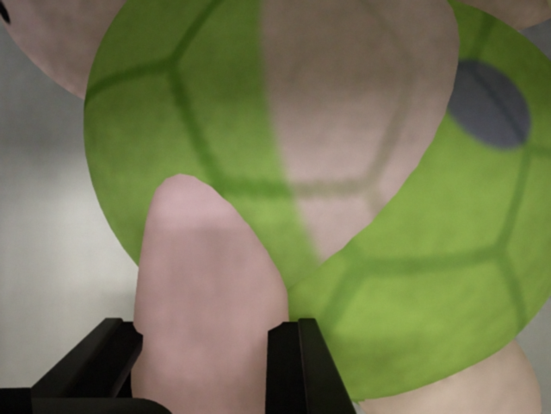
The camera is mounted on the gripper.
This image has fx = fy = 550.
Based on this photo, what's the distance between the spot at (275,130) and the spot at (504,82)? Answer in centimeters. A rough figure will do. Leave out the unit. 8
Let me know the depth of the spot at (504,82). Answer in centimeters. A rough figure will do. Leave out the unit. 17
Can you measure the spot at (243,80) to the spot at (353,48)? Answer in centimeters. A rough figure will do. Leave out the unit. 3
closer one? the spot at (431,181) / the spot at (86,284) spot at (431,181)
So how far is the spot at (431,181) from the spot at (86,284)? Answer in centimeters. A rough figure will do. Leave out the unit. 17
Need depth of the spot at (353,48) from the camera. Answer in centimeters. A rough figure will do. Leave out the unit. 15
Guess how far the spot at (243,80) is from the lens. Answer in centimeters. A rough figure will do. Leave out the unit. 14
